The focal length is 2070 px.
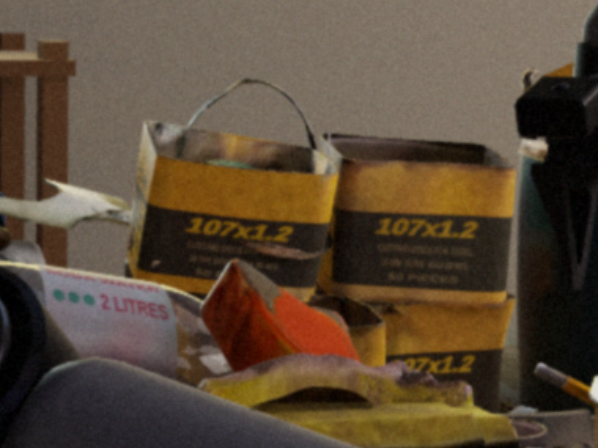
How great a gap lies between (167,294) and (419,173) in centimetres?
28.1

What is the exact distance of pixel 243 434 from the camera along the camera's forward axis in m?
0.543

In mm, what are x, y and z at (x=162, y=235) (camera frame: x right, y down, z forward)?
(-94, 8, 1433)

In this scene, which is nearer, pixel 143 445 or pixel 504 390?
pixel 143 445

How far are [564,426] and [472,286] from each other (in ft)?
0.415

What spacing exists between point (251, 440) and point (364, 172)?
0.920 metres

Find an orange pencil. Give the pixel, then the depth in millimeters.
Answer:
(545, 374), 1107 millimeters

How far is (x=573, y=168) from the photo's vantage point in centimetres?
123.4

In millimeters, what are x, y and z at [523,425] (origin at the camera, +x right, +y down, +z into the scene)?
(151, 136, 1394)

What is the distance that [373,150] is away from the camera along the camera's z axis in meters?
1.584

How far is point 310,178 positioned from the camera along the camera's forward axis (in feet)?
4.692

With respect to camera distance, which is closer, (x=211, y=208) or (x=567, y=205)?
(x=567, y=205)

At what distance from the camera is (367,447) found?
3.676ft

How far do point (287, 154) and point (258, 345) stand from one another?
37.4 cm

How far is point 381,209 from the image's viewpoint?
1.458 m

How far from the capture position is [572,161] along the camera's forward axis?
1211mm

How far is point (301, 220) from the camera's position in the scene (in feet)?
4.720

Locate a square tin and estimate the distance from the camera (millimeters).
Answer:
[194,187], 1422 millimeters

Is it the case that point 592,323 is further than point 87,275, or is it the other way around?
point 592,323
